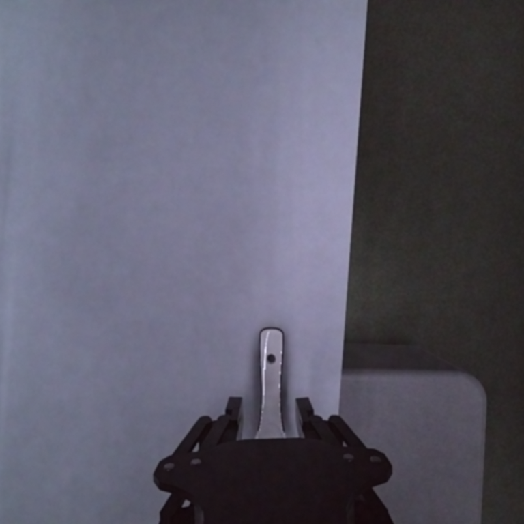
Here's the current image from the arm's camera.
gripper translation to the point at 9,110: Left by 172mm, up by 191mm and forward by 16mm
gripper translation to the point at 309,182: Right by 28mm, up by 145mm and forward by 24mm
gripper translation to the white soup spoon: Right by 3mm, up by 40mm and forward by 20mm
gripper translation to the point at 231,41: Left by 25mm, up by 241mm and forward by 20mm
